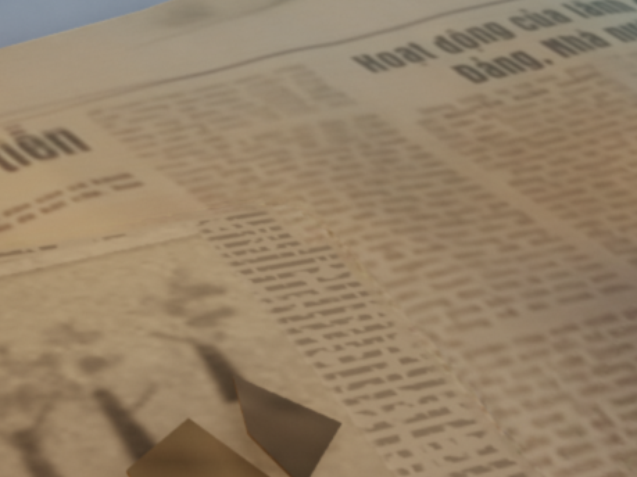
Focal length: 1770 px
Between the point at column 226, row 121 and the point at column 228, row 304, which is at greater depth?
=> point at column 226, row 121
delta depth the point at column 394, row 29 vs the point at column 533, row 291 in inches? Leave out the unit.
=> 4.8
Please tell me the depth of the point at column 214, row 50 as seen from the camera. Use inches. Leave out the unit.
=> 16.3
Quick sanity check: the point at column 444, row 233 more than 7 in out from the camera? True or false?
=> True
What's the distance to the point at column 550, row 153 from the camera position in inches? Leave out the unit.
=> 14.3
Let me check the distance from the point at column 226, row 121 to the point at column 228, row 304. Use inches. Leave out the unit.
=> 3.4
